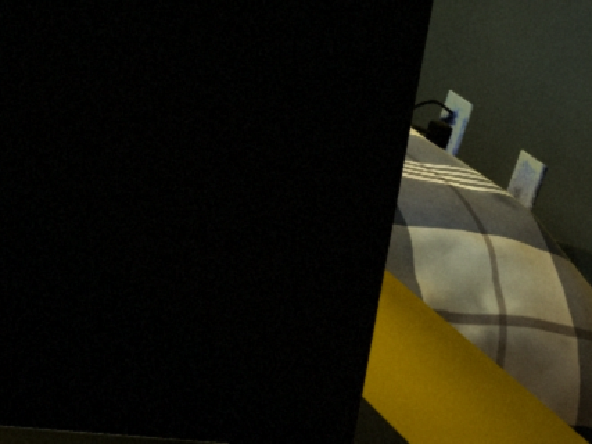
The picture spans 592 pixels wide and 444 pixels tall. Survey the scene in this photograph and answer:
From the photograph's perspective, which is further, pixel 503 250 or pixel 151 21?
pixel 503 250

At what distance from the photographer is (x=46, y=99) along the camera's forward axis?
0.586m

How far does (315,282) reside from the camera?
63.6 cm

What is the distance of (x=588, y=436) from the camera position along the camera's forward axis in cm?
168.0

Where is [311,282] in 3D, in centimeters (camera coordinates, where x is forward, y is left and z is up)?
(63.5, -0.4, -1.7)

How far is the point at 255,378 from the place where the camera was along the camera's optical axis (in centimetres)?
63.0

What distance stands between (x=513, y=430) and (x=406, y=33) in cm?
18.0

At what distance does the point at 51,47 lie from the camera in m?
0.585

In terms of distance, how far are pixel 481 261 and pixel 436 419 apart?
36.04 inches

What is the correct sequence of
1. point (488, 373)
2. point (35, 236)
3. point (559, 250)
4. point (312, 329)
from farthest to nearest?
point (559, 250) > point (488, 373) > point (312, 329) > point (35, 236)

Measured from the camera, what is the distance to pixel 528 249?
5.586ft

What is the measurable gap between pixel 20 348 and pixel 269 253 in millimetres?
79

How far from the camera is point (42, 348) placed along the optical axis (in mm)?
596

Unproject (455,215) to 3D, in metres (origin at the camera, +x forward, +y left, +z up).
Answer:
(1.670, -0.121, 0.005)

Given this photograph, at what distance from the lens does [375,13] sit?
2.076 ft

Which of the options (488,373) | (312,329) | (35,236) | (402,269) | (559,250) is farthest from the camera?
(559,250)

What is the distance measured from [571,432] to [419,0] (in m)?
0.204

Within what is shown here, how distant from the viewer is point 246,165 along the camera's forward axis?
619 mm

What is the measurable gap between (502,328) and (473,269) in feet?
0.159

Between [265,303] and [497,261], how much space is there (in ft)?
3.440

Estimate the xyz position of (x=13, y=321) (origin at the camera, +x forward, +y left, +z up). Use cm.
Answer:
(59.0, 7.6, -2.7)

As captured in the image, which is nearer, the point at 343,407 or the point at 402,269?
the point at 343,407

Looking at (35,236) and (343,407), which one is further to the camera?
(343,407)
